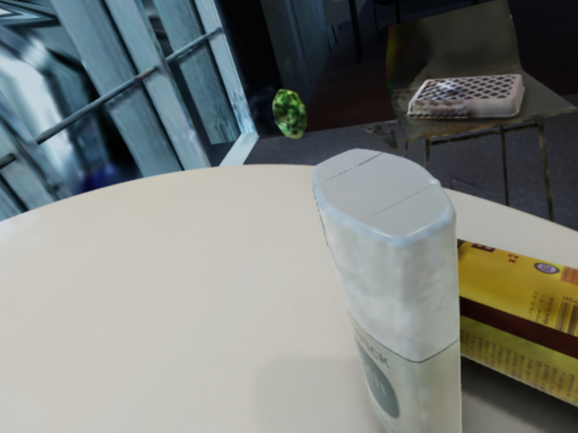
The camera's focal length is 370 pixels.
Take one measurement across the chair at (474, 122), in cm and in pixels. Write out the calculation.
True size: about 43.0 cm
Edges: (404, 140), (566, 100)
Apparent size = sqrt((566 - 404)^2 + (140 - 100)^2) = 167 px
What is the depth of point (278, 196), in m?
0.327
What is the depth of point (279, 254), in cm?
26.3
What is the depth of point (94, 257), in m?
0.323
